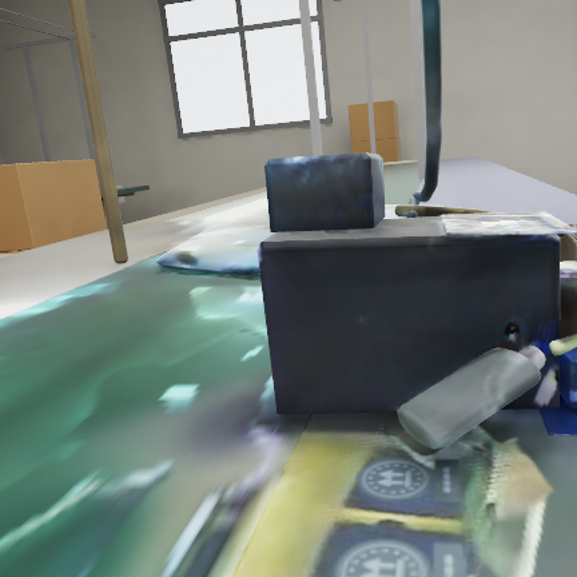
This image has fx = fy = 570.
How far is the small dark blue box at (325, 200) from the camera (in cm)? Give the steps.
Real span ≈ 4.4 cm
Endpoints: (323, 155), (327, 229)
Span in the image = sqrt((327 - 323)^2 + (229 - 155)^2) = 74 px
Depth = focal length * real span / span in the image = 570 * 4.4 / 74 = 33.9 cm
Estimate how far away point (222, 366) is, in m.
0.431
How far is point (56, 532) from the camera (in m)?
0.249
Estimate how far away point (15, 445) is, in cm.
33.4
